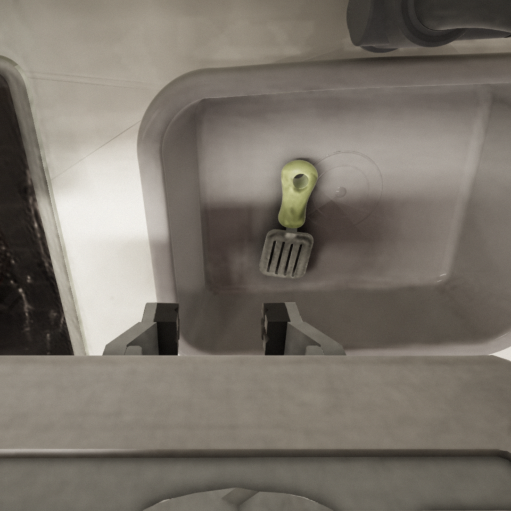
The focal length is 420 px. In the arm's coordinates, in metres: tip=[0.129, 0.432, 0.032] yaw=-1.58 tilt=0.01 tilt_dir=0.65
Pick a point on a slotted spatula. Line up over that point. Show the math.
Slotted spatula: at (297, 196)
Where the gripper would land: (216, 220)
Error right in the picture: about 0.053 m
Error up in the picture: about 0.024 m
Picture right, in the arm's axes = (cos(yaw), sin(yaw)) = (cos(-1.58), sin(-1.58)) = (-0.009, -1.000)
Picture up, in the arm's axes = (-sin(yaw), cos(yaw)) = (1.000, -0.009)
Move = error right * picture right + error up * picture up = 0.053 * (-0.009, -1.000) + 0.024 * (1.000, -0.009) = (0.024, -0.053) m
Target = tip + move = (0.129, 0.432) + (0.024, -0.053) = (0.153, 0.379) m
Length of the move = sqrt(0.024^2 + (-0.053)^2) = 0.058 m
Lined up before the move (within 0.02 m)? 0.058 >= 0.02, so no
